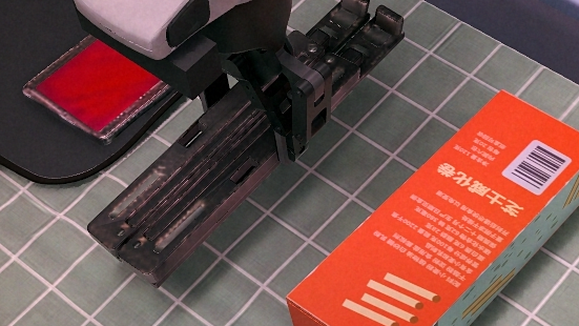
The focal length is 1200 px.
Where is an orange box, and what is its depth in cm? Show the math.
Position in the image: (468, 184)
Opposite edges: (400, 187), (500, 291)
Size in the image = √((500 − 400)² + (291 − 187)²) = 144 px
Actual size ≈ 9.5 cm
Depth = focal length × actual size ÷ size in the image = 1200 × 9.5 ÷ 144 = 79.2 cm
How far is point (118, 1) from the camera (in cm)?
64.7
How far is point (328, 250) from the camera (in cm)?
82.7
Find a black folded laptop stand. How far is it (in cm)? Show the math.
Position in the image: (179, 189)
Opposite edges: (160, 154), (223, 220)
Size in the image = √((223 − 160)² + (220 − 154)²) = 91 px
Actual size ≈ 6.3 cm
Depth = focal length × actual size ÷ size in the image = 1200 × 6.3 ÷ 91 = 83.1 cm
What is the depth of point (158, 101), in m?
0.901
